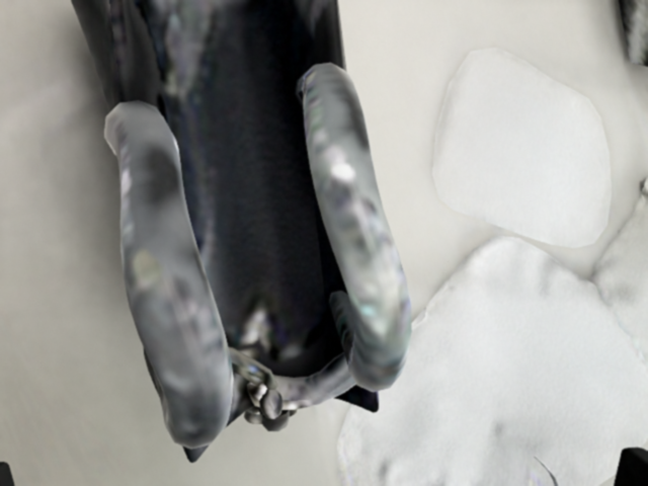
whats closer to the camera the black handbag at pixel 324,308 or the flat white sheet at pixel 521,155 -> the black handbag
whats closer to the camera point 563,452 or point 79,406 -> point 79,406
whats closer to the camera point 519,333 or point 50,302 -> point 50,302
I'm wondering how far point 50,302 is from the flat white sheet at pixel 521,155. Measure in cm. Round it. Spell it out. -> thirty centimetres
